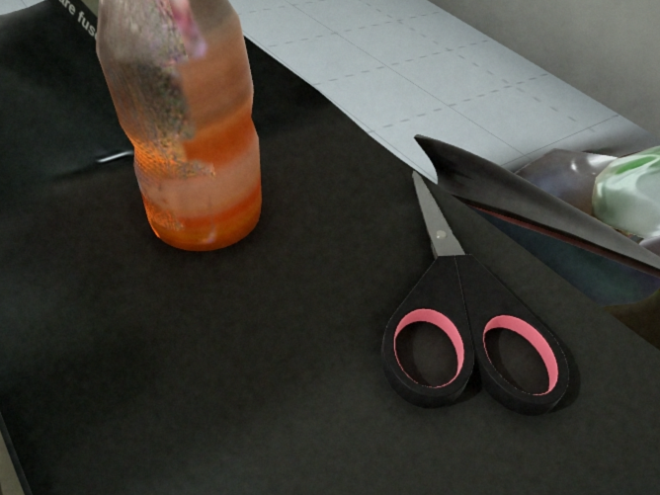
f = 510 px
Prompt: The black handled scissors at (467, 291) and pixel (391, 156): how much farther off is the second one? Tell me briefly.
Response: My estimate is 7.3cm.

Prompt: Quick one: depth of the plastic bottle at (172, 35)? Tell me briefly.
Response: About 14.7cm from the camera.

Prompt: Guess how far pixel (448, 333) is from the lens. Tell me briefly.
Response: Roughly 17.7cm.

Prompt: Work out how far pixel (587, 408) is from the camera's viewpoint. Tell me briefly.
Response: It's roughly 16.2cm from the lens.

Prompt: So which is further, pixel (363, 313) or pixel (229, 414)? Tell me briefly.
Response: Pixel (363, 313) is farther.

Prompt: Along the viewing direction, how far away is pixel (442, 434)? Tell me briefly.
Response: 15.2cm.

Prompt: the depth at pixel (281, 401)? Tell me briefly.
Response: Looks like 15.7cm.

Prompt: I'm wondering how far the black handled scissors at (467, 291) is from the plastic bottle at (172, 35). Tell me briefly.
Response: 12.7cm or so.

